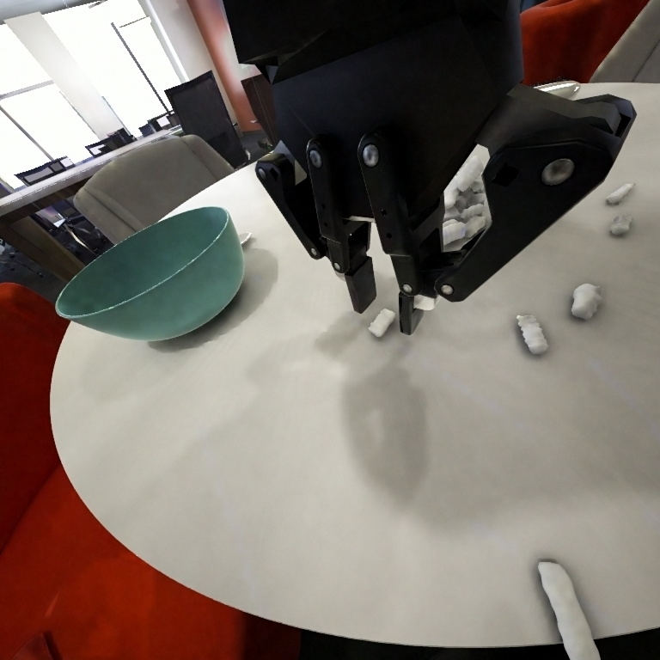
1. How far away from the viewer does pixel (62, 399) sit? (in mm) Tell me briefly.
The camera sees pixel (62, 399) at a depth of 220 millimetres.
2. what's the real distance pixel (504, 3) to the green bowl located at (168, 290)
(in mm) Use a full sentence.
From pixel (504, 3) to the green bowl located at (168, 290) it is 205 millimetres.
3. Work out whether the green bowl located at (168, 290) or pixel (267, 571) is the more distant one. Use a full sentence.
From the camera's viewpoint, the farther of the green bowl located at (168, 290) and pixel (267, 571) is the green bowl located at (168, 290).
